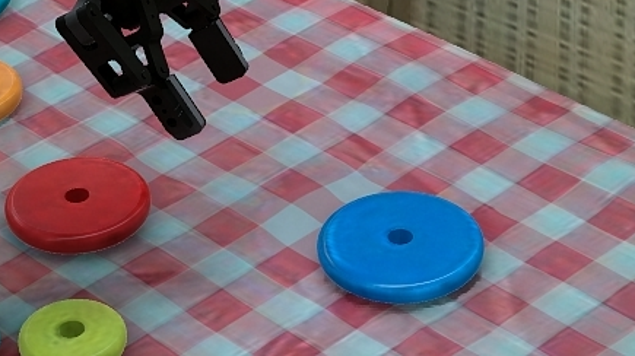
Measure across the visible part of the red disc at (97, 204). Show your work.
True size: about 9.9 cm
Edge pixels: (4, 204), (151, 204)
Size in pixels = 151 - 4 = 147 px
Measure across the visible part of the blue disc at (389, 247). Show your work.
True size: about 10.8 cm
Edge pixels: (316, 247), (484, 247)
Size in pixels = 484 - 316 = 168 px
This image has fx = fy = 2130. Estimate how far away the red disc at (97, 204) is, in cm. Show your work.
Distance = focal length * true size / size in pixels = 2130 * 9.9 / 147 = 143.4 cm
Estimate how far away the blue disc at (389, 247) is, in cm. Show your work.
Distance = focal length * true size / size in pixels = 2130 * 10.8 / 168 = 136.9 cm
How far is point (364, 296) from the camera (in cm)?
134.6
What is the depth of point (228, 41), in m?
1.281
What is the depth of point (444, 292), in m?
1.344
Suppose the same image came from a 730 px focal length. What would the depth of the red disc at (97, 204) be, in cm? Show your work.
Distance = focal length * true size / size in pixels = 730 * 9.9 / 147 = 49.2 cm
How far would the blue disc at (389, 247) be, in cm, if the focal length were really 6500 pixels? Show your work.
Distance = focal length * true size / size in pixels = 6500 * 10.8 / 168 = 417.9 cm
